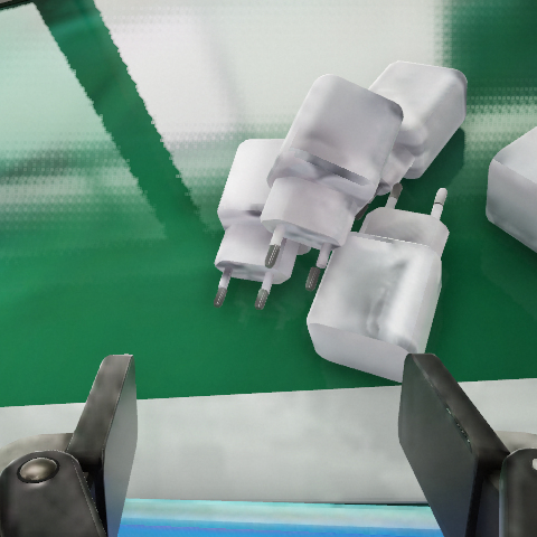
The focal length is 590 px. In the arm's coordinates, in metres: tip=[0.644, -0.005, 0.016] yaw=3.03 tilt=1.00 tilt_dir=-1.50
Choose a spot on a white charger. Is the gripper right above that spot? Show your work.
White charger: pixel (359, 140)
Where the gripper would land: (322, 491)
Gap right in the image ≈ 0.033 m
Gap up in the image ≈ 0.113 m
Image right, in the arm's axes = (cos(yaw), sin(yaw)) = (cos(3.03), sin(3.03)) = (-0.994, 0.111)
Image up, in the arm's axes = (-sin(yaw), cos(yaw)) = (-0.111, -0.994)
Move = gap right × image right + gap up × image up = 0.033 × (-0.994, 0.111) + 0.113 × (-0.111, -0.994) = (-0.045, -0.109) m
New position = tip + move = (0.644, -0.005) + (-0.045, -0.109) = (0.599, -0.114) m
Length of the move = √((-0.045)² + (-0.109)²) = 0.118 m
Lined up (within 0.02 m)? 0.118 ≥ 0.02, so no
